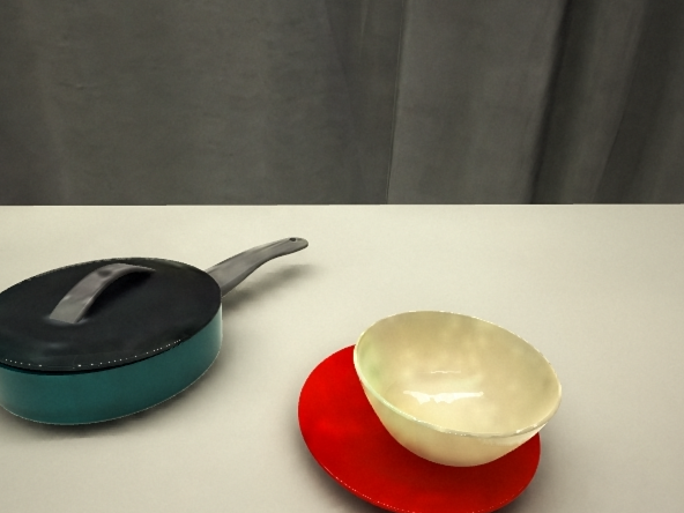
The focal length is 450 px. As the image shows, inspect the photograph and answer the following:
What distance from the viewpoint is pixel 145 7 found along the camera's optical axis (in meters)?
0.564

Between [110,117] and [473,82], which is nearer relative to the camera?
[110,117]

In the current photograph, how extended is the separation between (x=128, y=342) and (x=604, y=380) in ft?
0.789

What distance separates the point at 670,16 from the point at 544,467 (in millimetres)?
786

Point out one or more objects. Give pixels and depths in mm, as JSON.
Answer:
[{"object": "cream yellow bowl", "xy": [455, 406], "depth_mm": 211}, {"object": "teal frying pan", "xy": [156, 384], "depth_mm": 202}]

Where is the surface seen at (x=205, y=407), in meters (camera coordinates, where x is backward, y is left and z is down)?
(-0.211, 0.064, 0.070)

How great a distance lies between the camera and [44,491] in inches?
6.56

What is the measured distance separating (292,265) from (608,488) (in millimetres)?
245

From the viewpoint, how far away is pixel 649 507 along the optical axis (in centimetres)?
17.6

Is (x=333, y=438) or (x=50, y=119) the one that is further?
(x=50, y=119)

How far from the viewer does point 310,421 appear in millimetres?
191

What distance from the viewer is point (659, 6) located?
679mm

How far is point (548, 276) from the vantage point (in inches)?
14.47

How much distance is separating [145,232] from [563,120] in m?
0.651

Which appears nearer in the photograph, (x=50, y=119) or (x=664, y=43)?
(x=50, y=119)

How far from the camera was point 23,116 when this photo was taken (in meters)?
0.591

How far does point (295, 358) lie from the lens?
0.249 metres

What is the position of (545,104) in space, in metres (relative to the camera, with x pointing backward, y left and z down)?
(-0.710, -0.318, -0.237)
